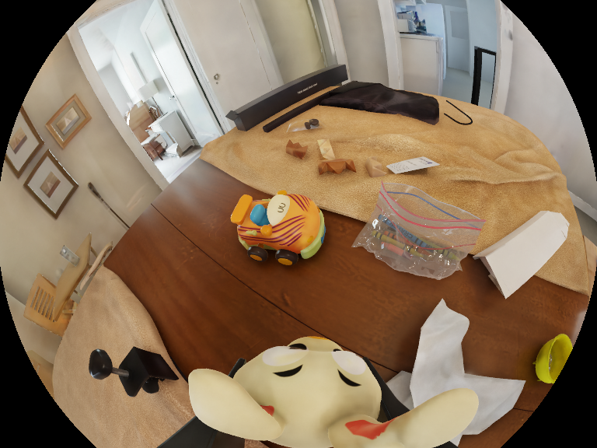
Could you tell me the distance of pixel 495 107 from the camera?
863mm

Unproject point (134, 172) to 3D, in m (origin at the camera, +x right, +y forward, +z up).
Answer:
(-1.383, 1.326, 0.435)

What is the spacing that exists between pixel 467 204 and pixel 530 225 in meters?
0.11

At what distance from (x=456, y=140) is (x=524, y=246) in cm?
29.2

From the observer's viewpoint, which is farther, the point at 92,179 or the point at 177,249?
the point at 92,179

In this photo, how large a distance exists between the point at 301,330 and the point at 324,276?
7.2 centimetres

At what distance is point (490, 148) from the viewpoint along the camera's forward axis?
11.62 inches

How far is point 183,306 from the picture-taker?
27.0cm

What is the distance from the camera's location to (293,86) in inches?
23.98

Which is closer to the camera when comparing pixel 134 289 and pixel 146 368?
pixel 146 368

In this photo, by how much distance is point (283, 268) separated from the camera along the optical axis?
272mm

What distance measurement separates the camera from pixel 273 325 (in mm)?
225

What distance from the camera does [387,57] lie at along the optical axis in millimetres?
1159

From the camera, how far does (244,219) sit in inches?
10.79

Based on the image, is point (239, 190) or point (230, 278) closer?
point (230, 278)

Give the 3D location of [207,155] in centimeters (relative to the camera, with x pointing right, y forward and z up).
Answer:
(-27.0, 55.0, 20.3)

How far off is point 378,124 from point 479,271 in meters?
0.38
